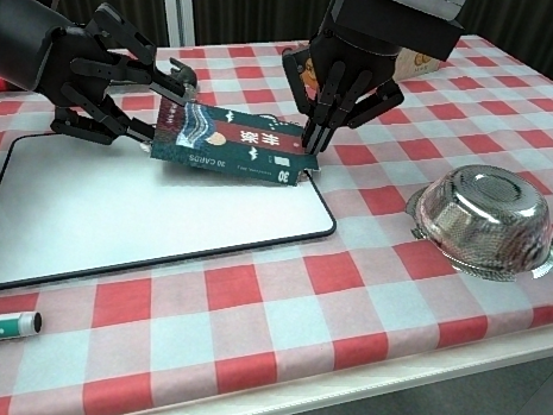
**Work out how much farther point (39, 207) lies from the camera than point (52, 274) does. Use meters. A rough figure will do.**
0.06

**What is the distance between the camera and point (525, 269)? Use meters. A rough figure will do.**
0.36

**I need to know which of point (359, 68) and point (37, 117) is farther from the camera.**
point (37, 117)

